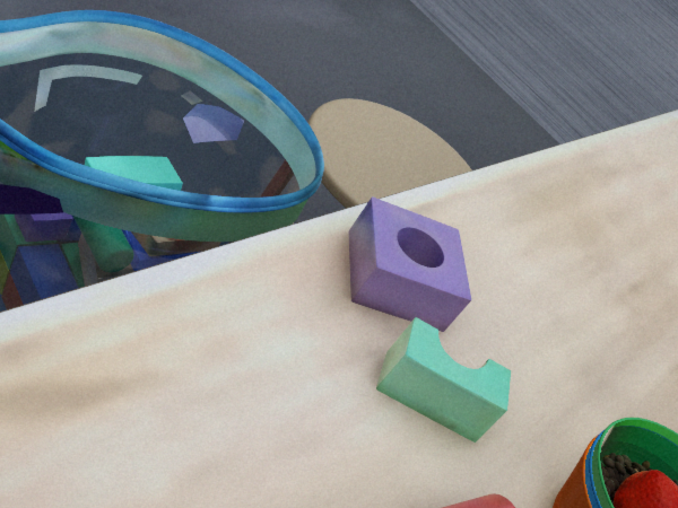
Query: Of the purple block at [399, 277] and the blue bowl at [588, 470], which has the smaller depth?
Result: The blue bowl
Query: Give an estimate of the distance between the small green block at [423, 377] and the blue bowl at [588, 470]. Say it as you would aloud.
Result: One hundred twelve millimetres
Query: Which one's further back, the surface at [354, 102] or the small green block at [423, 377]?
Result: The surface at [354, 102]
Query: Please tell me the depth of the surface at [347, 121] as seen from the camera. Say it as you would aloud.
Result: One thousand three hundred sixty-four millimetres
